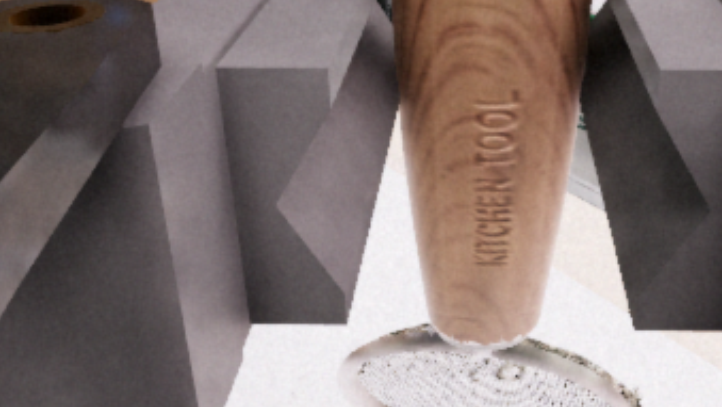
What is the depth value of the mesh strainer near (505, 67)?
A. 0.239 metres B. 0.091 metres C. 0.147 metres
B.
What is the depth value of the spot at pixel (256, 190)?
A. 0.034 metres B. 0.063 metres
B.
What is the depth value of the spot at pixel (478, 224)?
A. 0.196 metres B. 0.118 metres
B.
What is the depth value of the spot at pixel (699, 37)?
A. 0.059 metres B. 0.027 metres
A.
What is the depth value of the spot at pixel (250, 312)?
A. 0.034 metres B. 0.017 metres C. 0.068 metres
C.
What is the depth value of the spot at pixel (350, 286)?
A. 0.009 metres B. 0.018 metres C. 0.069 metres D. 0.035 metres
C.
